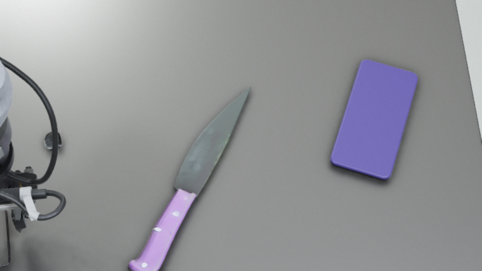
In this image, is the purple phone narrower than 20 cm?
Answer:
Yes
